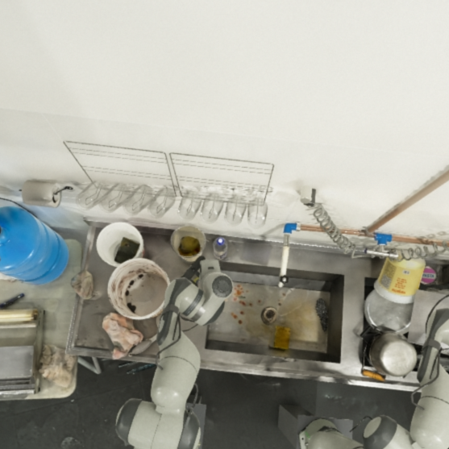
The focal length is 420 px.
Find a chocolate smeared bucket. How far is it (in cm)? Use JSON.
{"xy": [143, 290], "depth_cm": 183.9}
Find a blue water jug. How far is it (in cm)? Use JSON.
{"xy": [18, 234], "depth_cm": 161.2}
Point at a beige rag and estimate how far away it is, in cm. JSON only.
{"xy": [57, 364], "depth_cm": 183.8}
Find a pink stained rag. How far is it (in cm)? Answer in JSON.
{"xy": [122, 332], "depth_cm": 176.0}
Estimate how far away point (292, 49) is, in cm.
71.2
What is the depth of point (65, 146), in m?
1.166
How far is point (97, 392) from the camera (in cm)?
256.5
